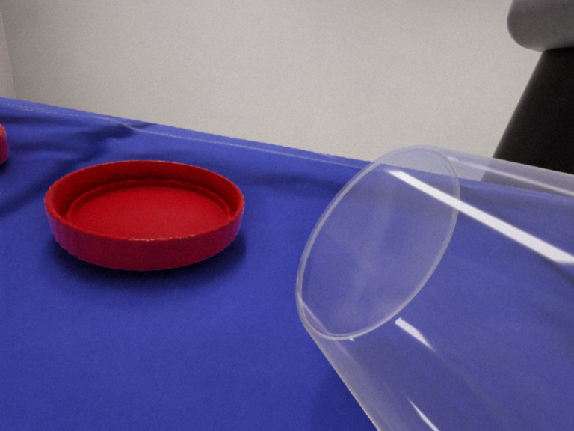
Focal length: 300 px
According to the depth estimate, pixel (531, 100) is 13.3 inches from the camera.
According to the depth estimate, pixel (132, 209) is 3.7 inches from the camera.
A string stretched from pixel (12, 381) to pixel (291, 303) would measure 2.1 inches.
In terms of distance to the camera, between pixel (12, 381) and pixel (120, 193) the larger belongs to pixel (120, 193).
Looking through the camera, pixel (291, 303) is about 3.0 inches away.
